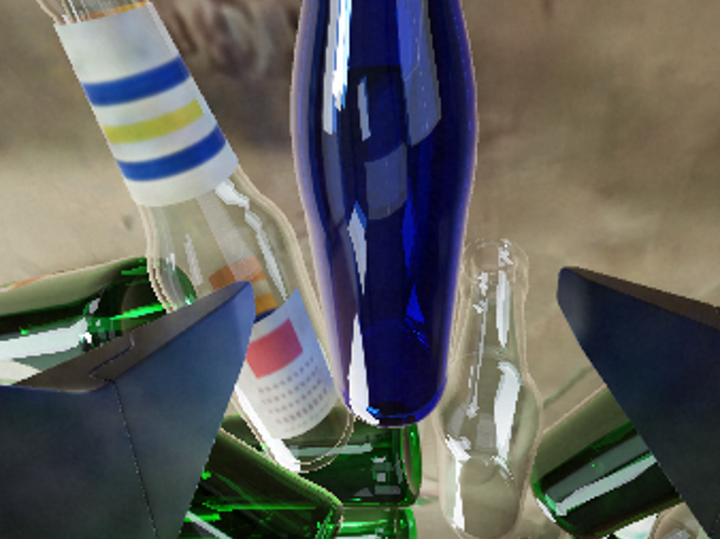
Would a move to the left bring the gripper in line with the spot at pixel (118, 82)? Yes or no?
yes

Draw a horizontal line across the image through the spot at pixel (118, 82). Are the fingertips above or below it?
below

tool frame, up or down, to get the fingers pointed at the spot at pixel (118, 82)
up

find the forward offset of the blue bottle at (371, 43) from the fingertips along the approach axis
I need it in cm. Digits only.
0.7

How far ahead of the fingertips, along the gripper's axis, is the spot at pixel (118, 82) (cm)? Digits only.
2.8

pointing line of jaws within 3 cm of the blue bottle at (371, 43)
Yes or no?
no

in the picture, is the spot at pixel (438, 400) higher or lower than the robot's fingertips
lower

